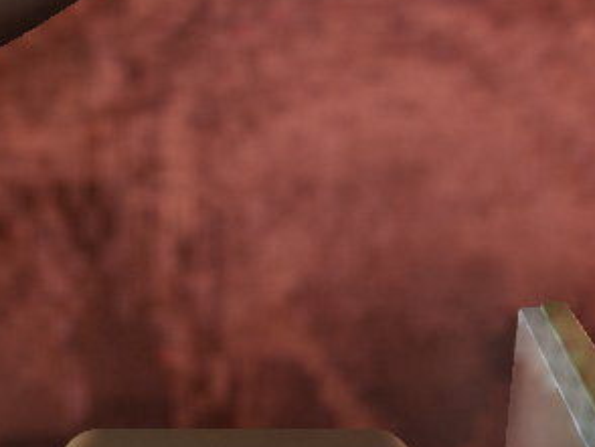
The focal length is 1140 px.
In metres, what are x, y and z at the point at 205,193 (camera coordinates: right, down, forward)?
(-0.012, -0.004, 0.147)

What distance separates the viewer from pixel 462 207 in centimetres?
15.6

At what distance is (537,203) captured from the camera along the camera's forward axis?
0.158m

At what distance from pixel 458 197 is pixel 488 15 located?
0.081ft

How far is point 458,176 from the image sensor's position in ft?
0.506

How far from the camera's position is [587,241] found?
0.531ft

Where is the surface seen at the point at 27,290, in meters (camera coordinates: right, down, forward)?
(-0.037, 0.009, 0.154)

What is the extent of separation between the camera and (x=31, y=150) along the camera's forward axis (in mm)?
149

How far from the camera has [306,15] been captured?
146 millimetres

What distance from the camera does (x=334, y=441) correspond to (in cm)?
7.4

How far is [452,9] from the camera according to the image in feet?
0.484

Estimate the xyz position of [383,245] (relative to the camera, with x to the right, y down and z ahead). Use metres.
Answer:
(0.012, 0.003, 0.156)

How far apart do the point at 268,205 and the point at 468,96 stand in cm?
3.0

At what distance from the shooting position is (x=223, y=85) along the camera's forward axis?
0.476 ft
